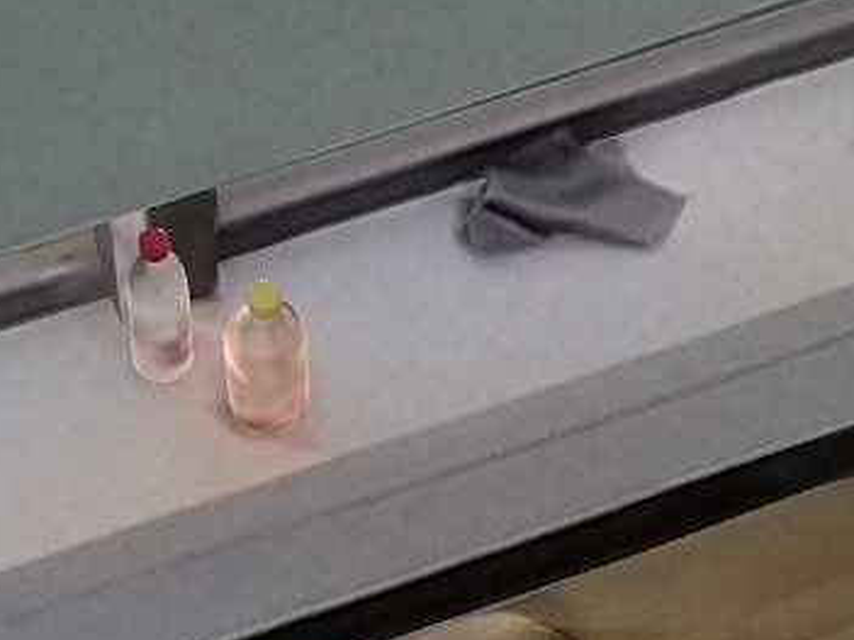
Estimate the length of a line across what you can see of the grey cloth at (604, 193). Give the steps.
True size ≈ 23.9 cm
Edges: (472, 205), (683, 187)
Apparent size = √((683 − 472)² + (205 − 187)²) = 212 px
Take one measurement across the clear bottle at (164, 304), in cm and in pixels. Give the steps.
True size ≈ 6.2 cm
Edges: (129, 307), (189, 303)
Apparent size = √((189 − 129)² + (307 − 303)²) = 60 px
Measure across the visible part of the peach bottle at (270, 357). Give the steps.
True size ≈ 8.8 cm
Edges: (223, 357), (308, 357)
Apparent size = 308 − 223 = 85 px
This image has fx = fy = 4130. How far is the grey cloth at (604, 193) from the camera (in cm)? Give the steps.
Depth = focal length × true size ÷ apparent size = 4130 × 23.9 ÷ 212 = 465.6 cm
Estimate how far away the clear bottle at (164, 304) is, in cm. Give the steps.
Depth = focal length × true size ÷ apparent size = 4130 × 6.2 ÷ 60 = 426.8 cm
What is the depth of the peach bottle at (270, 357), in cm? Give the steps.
Depth = focal length × true size ÷ apparent size = 4130 × 8.8 ÷ 85 = 427.6 cm
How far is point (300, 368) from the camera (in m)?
4.263
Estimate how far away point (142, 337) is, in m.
4.317
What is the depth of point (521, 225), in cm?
448.5
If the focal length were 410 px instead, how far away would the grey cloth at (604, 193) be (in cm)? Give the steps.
Depth = focal length × true size ÷ apparent size = 410 × 23.9 ÷ 212 = 46.2 cm
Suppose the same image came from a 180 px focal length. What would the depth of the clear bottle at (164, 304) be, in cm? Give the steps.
Depth = focal length × true size ÷ apparent size = 180 × 6.2 ÷ 60 = 18.6 cm
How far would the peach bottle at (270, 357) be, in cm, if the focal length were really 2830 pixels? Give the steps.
Depth = focal length × true size ÷ apparent size = 2830 × 8.8 ÷ 85 = 293.0 cm
